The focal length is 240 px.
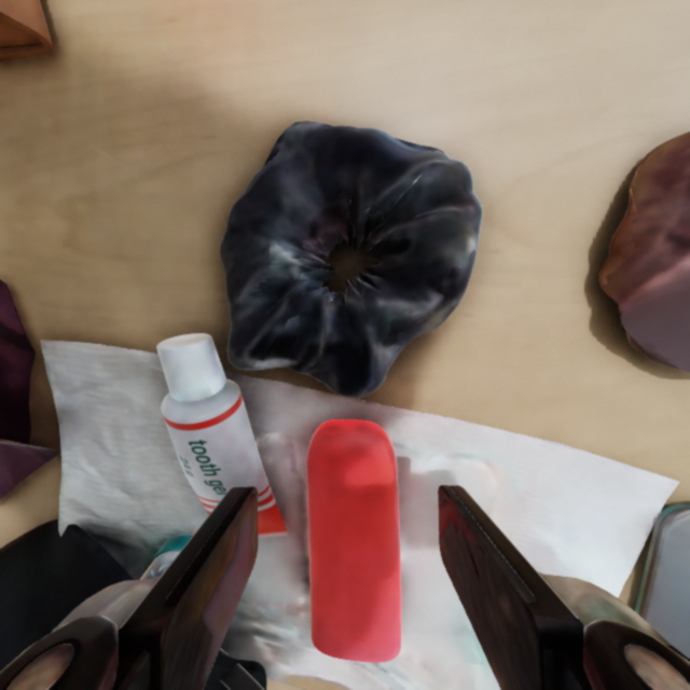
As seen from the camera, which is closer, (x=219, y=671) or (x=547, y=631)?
(x=547, y=631)

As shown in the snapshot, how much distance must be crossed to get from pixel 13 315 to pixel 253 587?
168 mm

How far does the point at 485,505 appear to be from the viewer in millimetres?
112

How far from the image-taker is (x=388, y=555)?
0.309 ft

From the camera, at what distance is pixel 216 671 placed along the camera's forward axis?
0.101 m

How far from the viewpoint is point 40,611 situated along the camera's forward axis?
3.99 inches

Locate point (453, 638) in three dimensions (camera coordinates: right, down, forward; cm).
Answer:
(5.8, 15.8, 12.7)

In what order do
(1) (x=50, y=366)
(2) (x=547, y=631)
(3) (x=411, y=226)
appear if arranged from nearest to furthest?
1. (2) (x=547, y=631)
2. (3) (x=411, y=226)
3. (1) (x=50, y=366)

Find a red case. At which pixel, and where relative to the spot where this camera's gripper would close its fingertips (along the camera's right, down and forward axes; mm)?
(355, 529), offset (3, 21, 18)

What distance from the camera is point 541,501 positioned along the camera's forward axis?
11.1 centimetres

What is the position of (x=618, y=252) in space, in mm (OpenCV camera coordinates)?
(94, -32, 81)

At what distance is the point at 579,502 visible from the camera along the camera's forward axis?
11.1 cm

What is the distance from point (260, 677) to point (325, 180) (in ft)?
0.727

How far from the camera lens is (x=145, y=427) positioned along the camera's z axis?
0.348 ft

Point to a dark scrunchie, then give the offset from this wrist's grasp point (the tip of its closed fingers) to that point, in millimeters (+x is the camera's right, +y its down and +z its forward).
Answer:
(344,336), offset (-1, -54, 5)

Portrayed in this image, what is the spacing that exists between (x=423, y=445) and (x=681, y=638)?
0.559ft

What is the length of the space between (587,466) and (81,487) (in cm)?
23.2

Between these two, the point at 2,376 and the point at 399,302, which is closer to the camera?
the point at 399,302

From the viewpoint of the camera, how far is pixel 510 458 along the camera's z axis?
0.106 m
